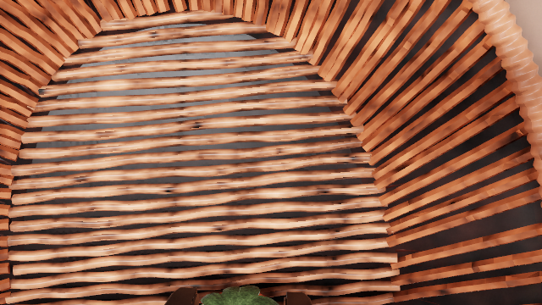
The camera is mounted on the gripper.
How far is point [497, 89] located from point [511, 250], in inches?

1.9 in.

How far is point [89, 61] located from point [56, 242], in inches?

2.3 in.

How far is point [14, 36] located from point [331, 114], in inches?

3.8 in.

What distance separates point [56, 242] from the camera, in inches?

6.5 in.

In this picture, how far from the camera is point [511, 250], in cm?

14.9 cm.

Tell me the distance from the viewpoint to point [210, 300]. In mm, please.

147 mm.

